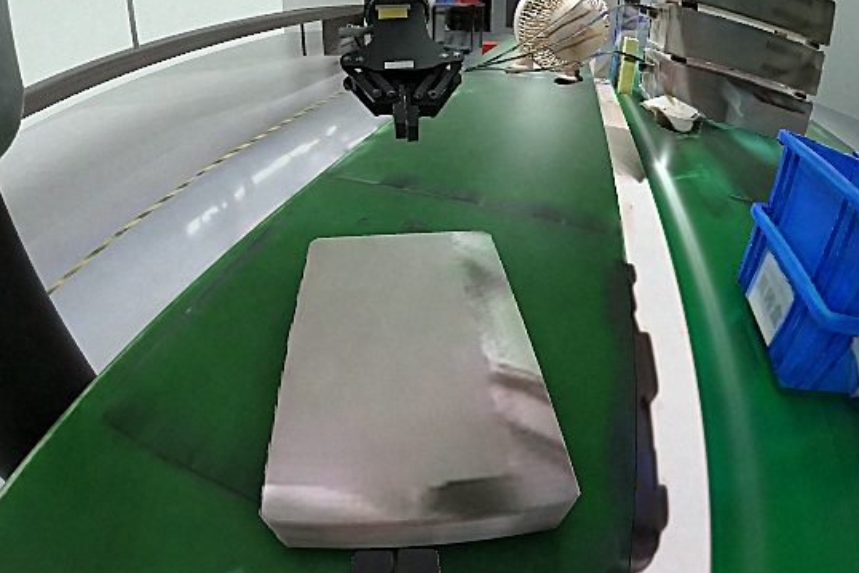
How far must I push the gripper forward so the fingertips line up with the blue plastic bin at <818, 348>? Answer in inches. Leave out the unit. 3.9
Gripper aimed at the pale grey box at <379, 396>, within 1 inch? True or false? true
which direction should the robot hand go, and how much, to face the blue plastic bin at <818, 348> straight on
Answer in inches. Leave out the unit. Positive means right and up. +9.1, +0.4
